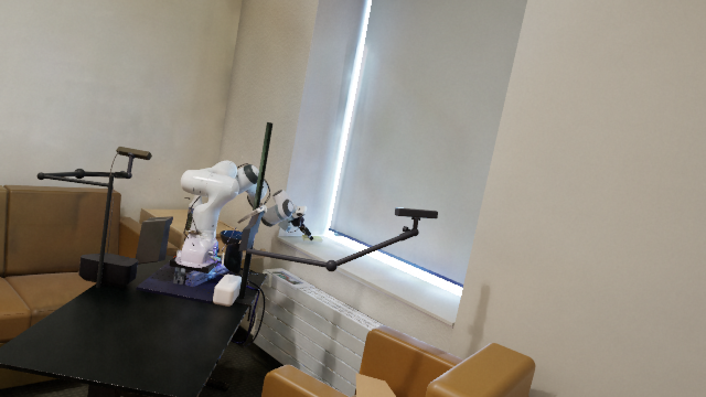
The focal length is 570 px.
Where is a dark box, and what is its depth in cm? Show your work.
Position in the image: (127, 271)
Endpoints: (102, 268), (136, 274)
Span in pixels = sqrt((136 - 102)^2 + (274 - 268)^2) = 35 px
Real span ≈ 13.0 cm
Distance = focal length * real span / span in pixels = 570 * 13.0 / 35 = 211.7 cm
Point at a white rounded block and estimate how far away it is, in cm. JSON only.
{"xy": [224, 292], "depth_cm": 226.2}
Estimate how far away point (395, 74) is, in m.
3.240
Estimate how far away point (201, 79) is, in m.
3.654
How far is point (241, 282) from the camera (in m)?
2.367
